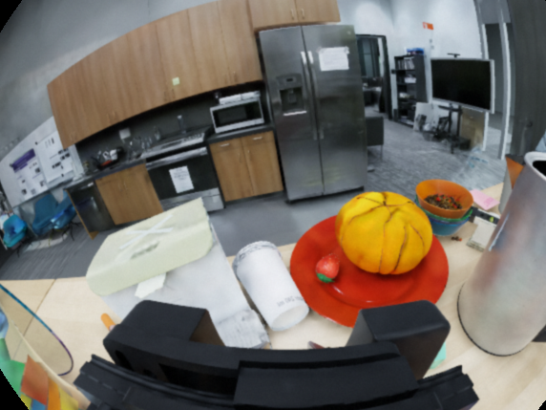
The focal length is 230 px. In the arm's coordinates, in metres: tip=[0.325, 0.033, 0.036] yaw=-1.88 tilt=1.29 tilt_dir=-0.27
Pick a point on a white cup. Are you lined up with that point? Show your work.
White cup: at (269, 273)
Where the gripper would land if lowered straight down: (304, 385)
Gap right in the picture ≈ -0.035 m
Gap up in the picture ≈ 0.134 m
Picture right, in the arm's axes = (cos(yaw), sin(yaw)) = (cos(-1.88), sin(-1.88)) = (-0.304, -0.953)
Picture up, in the arm's axes = (-sin(yaw), cos(yaw)) = (0.953, -0.304)
Move = gap right * picture right + gap up * picture up = -0.035 * (-0.304, -0.953) + 0.134 * (0.953, -0.304) = (0.138, -0.007) m
Target = tip + move = (0.325, 0.033) + (0.138, -0.007) = (0.463, 0.026) m
Length of the move = sqrt(0.138^2 + (-0.007)^2) = 0.138 m
Lined up (within 0.02 m)? 0.138 >= 0.02, so no
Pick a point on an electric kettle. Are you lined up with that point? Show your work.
Electric kettle: at (498, 304)
Where the gripper would land if lowered straight down: (304, 385)
Gap right in the picture ≈ 0.223 m
Gap up in the picture ≈ 0.009 m
Picture right, in the arm's axes = (cos(yaw), sin(yaw)) = (cos(-1.88), sin(-1.88)) = (-0.304, -0.953)
Picture up, in the arm's axes = (-sin(yaw), cos(yaw)) = (0.953, -0.304)
Move = gap right * picture right + gap up * picture up = 0.223 * (-0.304, -0.953) + 0.009 * (0.953, -0.304) = (-0.059, -0.215) m
Target = tip + move = (0.325, 0.033) + (-0.059, -0.215) = (0.266, -0.182) m
Length of the move = sqrt((-0.059)^2 + (-0.215)^2) = 0.223 m
Lined up (within 0.02 m)? 0.223 >= 0.02, so no
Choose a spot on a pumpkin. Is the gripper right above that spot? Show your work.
Pumpkin: at (390, 220)
Where the gripper would land if lowered straight down: (304, 385)
Gap right in the picture ≈ 0.130 m
Gap up in the picture ≈ 0.160 m
Picture right, in the arm's axes = (cos(yaw), sin(yaw)) = (cos(-1.88), sin(-1.88)) = (-0.304, -0.953)
Picture up, in the arm's axes = (-sin(yaw), cos(yaw)) = (0.953, -0.304)
Move = gap right * picture right + gap up * picture up = 0.130 * (-0.304, -0.953) + 0.160 * (0.953, -0.304) = (0.113, -0.173) m
Target = tip + move = (0.325, 0.033) + (0.113, -0.173) = (0.438, -0.140) m
Length of the move = sqrt(0.113^2 + (-0.173)^2) = 0.207 m
Lined up (within 0.02 m)? 0.207 >= 0.02, so no
